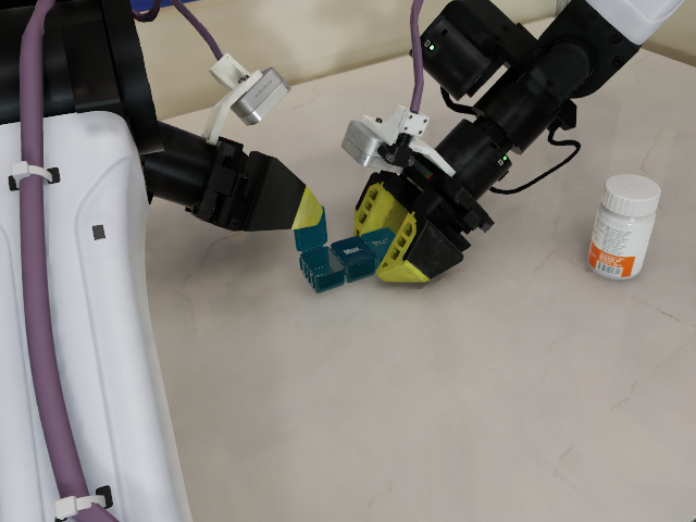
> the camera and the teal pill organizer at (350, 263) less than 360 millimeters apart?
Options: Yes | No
No
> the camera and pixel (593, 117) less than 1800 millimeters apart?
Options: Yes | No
Yes
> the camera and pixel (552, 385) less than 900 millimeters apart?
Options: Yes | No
Yes
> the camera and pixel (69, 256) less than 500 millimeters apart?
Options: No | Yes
Yes
